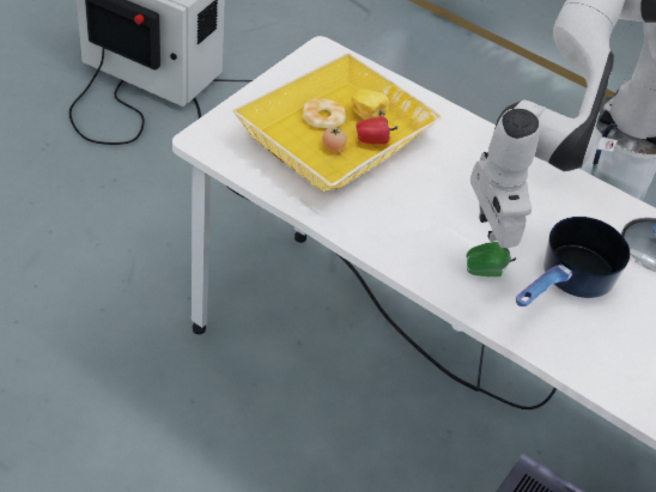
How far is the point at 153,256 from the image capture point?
3.085 m

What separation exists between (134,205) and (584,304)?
5.355 ft

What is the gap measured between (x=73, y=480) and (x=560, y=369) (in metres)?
1.292

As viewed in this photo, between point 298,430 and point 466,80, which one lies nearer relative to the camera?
point 298,430

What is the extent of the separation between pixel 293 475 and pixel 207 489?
0.227 m

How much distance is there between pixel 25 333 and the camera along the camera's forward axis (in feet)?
9.317

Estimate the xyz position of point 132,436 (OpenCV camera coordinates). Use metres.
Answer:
(-0.522, 0.507, 2.652)

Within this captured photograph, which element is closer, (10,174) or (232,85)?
(10,174)

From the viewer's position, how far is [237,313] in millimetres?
2969

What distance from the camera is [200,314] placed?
2.836 m

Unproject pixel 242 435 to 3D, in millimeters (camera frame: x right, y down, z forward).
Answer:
(-232, 509, 2690)

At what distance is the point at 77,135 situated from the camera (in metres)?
3.423

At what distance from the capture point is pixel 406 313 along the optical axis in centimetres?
303.7

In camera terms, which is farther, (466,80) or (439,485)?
(466,80)

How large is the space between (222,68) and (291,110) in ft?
4.339

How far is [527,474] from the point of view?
2215 mm

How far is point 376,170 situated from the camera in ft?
7.701
